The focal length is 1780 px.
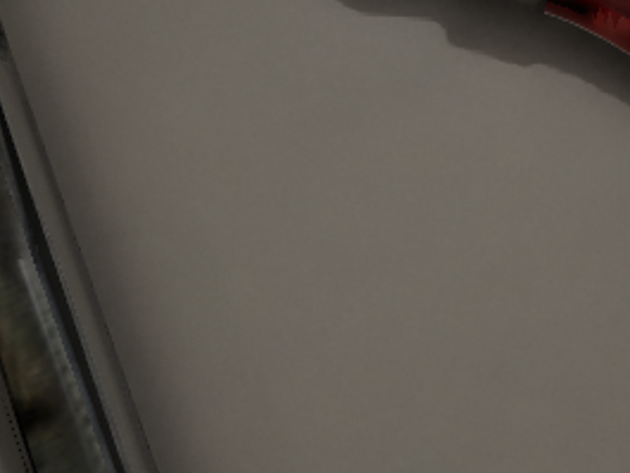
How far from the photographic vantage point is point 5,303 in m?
0.24

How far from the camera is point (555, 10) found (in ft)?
0.84

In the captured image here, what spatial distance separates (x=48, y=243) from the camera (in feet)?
0.78

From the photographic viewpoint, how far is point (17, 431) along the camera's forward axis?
0.23 metres

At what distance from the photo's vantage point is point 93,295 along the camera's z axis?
25.5 cm

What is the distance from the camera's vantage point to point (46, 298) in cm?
23.8
